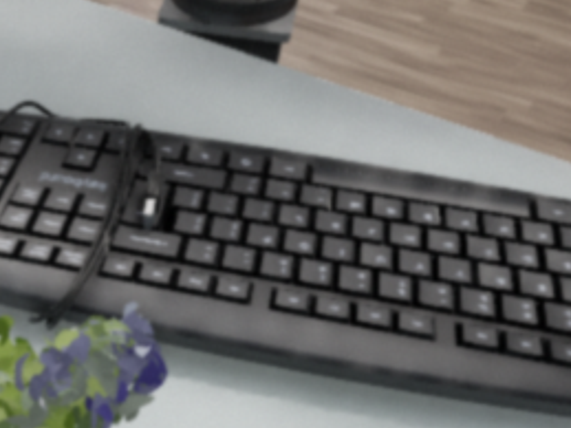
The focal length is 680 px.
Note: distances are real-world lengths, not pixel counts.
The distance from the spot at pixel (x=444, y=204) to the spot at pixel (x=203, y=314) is 0.156 metres.
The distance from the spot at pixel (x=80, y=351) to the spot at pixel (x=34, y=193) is 0.181 metres.
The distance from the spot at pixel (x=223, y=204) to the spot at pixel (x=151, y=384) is 0.169 metres.
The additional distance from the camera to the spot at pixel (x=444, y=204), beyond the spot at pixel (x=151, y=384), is 0.186 metres.
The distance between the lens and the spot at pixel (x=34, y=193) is 0.362 metres.
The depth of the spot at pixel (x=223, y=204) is 0.380 metres.
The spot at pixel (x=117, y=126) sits 0.424 metres from the camera.
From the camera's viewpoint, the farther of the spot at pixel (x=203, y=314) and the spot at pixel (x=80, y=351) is the spot at pixel (x=203, y=314).
